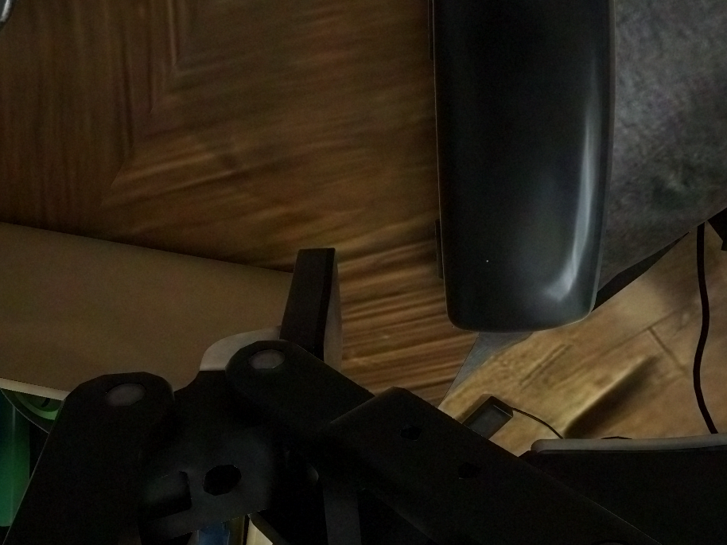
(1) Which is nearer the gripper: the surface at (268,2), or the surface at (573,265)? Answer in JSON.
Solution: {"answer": "surface at (573,265)"}
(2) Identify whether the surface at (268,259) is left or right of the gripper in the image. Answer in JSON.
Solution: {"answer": "left"}
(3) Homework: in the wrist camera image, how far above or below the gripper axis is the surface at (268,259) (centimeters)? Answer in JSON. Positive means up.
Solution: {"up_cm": -7.7}
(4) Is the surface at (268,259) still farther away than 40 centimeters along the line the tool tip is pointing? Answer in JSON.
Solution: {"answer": false}
